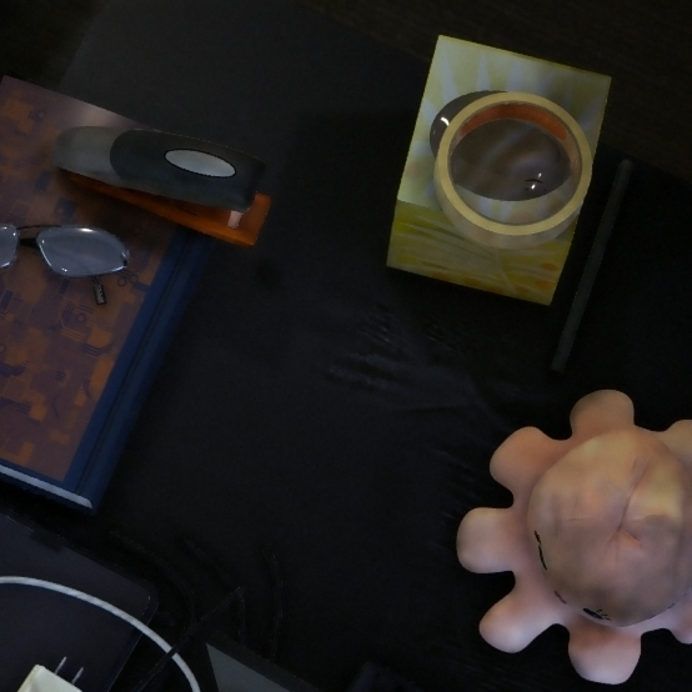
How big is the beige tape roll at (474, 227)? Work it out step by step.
True span ≈ 9.7 cm
Edge pixels: (487, 245), (537, 96)
Span in pixels = √((537 - 487)² + (245 - 96)²) = 157 px
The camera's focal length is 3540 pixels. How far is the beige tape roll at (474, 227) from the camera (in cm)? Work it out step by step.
Distance = focal length × true span / span in pixels = 3540 × 9.7 / 157 = 218.7 cm
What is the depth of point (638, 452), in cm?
215.2
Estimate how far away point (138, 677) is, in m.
2.201
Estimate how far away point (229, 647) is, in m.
1.805
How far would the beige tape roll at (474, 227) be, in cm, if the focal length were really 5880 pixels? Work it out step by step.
Distance = focal length × true span / span in pixels = 5880 × 9.7 / 157 = 363.3 cm
